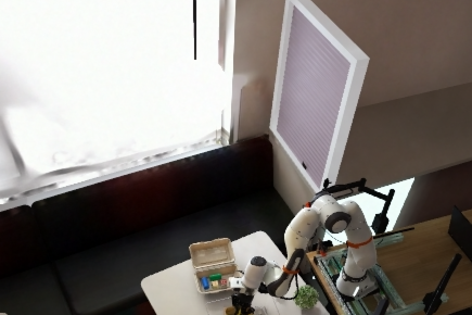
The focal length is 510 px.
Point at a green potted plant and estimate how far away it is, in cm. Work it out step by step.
Position in the image: (308, 297)
Opposite edges: (302, 308), (311, 286)
Size in pixels = √((311 - 302)² + (308 - 286)²) = 24 px
Actual size ≈ 11.9 cm
Depth = focal length · actual size / size in pixels = 510 · 11.9 / 24 = 252.9 cm
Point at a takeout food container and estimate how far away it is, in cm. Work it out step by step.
Position in the image: (208, 259)
Opposite edges: (196, 269), (234, 262)
Size in pixels = √((234 - 196)² + (269 - 262)²) = 39 px
Actual size ≈ 20.2 cm
Depth = focal length · actual size / size in pixels = 510 · 20.2 / 39 = 264.2 cm
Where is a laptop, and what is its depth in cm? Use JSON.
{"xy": [464, 231], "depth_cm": 292.1}
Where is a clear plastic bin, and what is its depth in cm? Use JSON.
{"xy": [217, 312], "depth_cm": 253.8}
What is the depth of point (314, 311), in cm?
263.8
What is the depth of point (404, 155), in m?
3.359
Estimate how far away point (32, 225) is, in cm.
280.8
